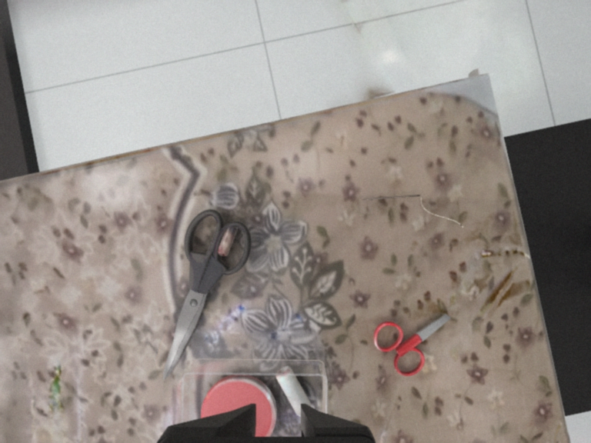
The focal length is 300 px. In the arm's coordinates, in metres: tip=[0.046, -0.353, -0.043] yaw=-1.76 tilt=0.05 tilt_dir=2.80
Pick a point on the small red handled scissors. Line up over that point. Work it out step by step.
Small red handled scissors: at (407, 347)
Going straight down, the gripper lands at: (281, 389)
Offset right in the image ≈ 0.080 m
Offset up in the image ≈ 0.028 m
Image right, in the arm's axes = (cos(yaw), sin(yaw)) = (cos(-1.76), sin(-1.76)) = (-0.188, -0.982)
Image up, in the arm's axes = (-sin(yaw), cos(yaw)) = (0.982, -0.188)
Move = offset right × image right + offset up × image up = 0.080 × (-0.188, -0.982) + 0.028 × (0.982, -0.188) = (0.012, -0.084) m
Target = tip + move = (0.046, -0.353) + (0.012, -0.084) = (0.058, -0.437) m
Length of the move = √(0.012² + (-0.084)²) = 0.085 m
Already lined up (within 0.02 m)? 0.085 ≥ 0.02, so no
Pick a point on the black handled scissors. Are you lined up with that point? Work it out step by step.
Black handled scissors: at (203, 275)
Going straight down, the gripper lands at: (281, 389)
Offset right in the image ≈ -0.050 m
Offset up in the image ≈ 0.074 m
Image right, in the arm's axes = (cos(yaw), sin(yaw)) = (cos(-1.76), sin(-1.76)) = (-0.188, -0.982)
Image up, in the arm's axes = (-sin(yaw), cos(yaw)) = (0.982, -0.188)
Move = offset right × image right + offset up × image up = -0.050 × (-0.188, -0.982) + 0.074 × (0.982, -0.188) = (0.082, 0.035) m
Target = tip + move = (0.046, -0.353) + (0.082, 0.035) = (0.128, -0.318) m
Length of the move = √(0.082² + 0.035²) = 0.089 m
Lined up (within 0.02 m)? 0.089 ≥ 0.02, so no
